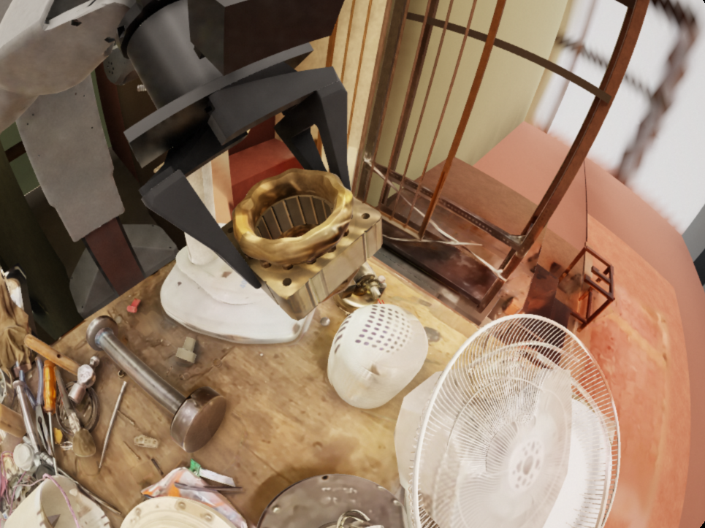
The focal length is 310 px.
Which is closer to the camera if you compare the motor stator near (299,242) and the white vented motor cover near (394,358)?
The motor stator
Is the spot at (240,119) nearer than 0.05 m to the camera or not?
No
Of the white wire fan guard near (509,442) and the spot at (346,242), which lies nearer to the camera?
The spot at (346,242)
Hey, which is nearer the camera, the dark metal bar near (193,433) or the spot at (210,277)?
The dark metal bar near (193,433)
